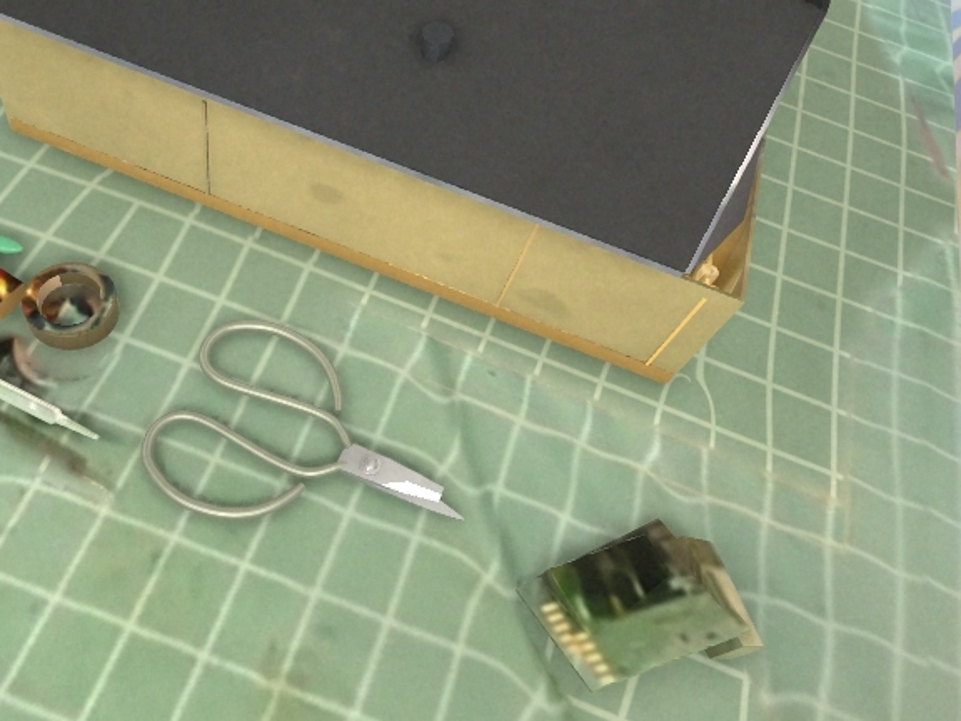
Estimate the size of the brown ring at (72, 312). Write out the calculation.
Real span ≈ 5.7 cm
Opposite edges: (26, 320), (116, 291)
Apparent span = √((116 − 26)² + (320 − 291)²) = 95 px
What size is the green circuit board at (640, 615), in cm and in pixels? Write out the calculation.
Real span ≈ 10.8 cm
Opposite edges: (562, 652), (729, 574)
Apparent span = √((729 − 562)² + (652 − 574)²) = 184 px
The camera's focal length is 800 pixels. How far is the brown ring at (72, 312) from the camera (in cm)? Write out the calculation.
Distance from the camera = focal length × real span / apparent span = 800 × 5.7 / 95 = 48.0 cm
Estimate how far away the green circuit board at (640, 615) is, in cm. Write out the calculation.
Distance from the camera = focal length × real span / apparent span = 800 × 10.8 / 184 = 47.0 cm
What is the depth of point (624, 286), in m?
0.500
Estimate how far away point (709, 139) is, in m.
0.437
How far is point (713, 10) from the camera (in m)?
0.439
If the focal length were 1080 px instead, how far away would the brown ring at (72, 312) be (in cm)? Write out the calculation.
Distance from the camera = focal length × real span / apparent span = 1080 × 5.7 / 95 = 64.8 cm
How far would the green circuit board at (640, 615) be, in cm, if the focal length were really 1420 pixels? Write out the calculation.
Distance from the camera = focal length × real span / apparent span = 1420 × 10.8 / 184 = 83.3 cm
